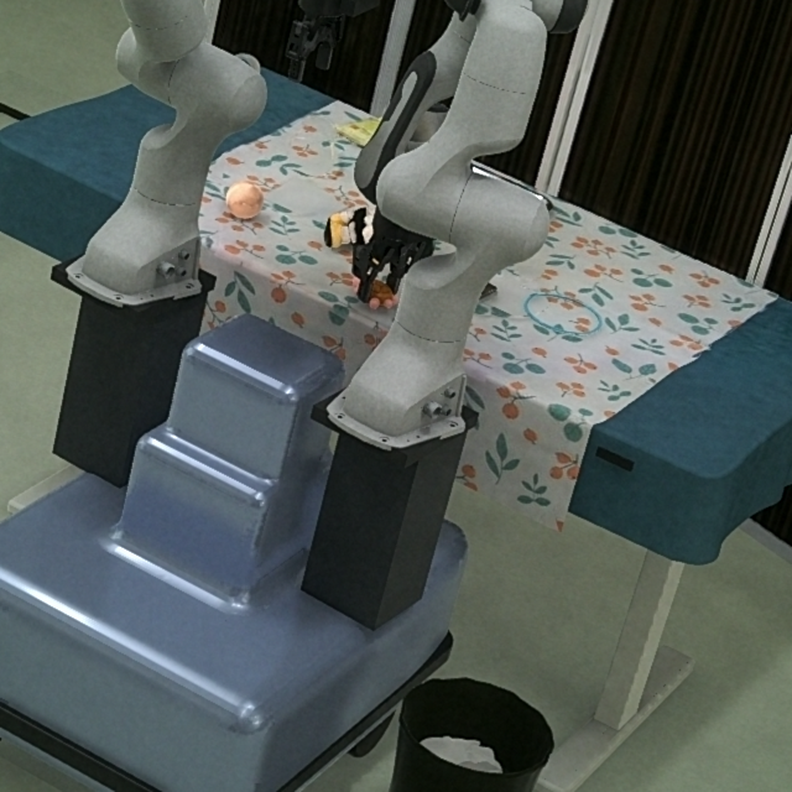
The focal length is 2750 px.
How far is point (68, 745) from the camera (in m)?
4.125
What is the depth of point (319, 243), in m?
4.578
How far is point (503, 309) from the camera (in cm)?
451.4
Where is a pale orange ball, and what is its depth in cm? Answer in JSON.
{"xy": [238, 199], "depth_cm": 456.0}
